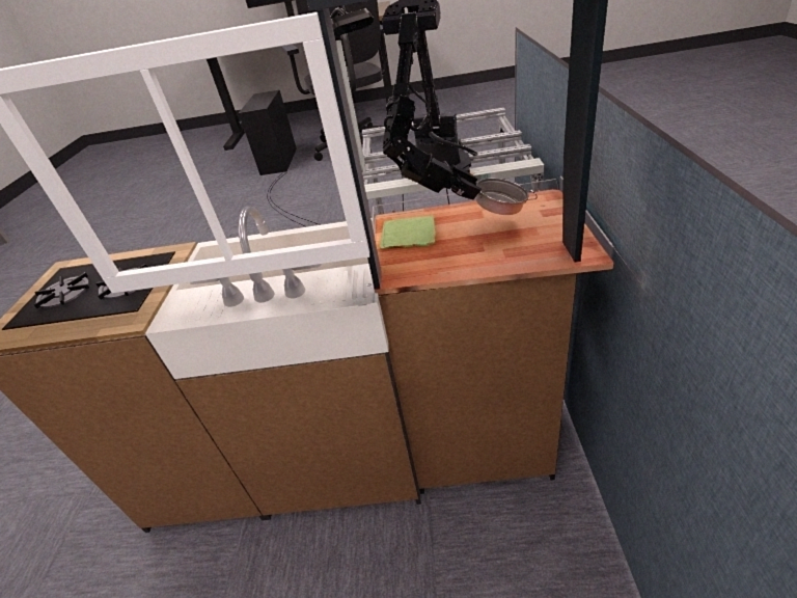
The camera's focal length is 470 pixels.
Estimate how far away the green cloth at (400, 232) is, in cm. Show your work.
Real size ≈ 10.6 cm
Endpoints: (381, 234), (434, 230)
Size in the image = √((434 - 381)² + (234 - 230)²) = 53 px
Depth = focal length × real size / size in the image = 470 × 10.6 / 53 = 94.0 cm
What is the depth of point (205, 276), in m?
0.74
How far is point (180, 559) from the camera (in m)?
1.19
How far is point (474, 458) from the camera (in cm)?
113.3
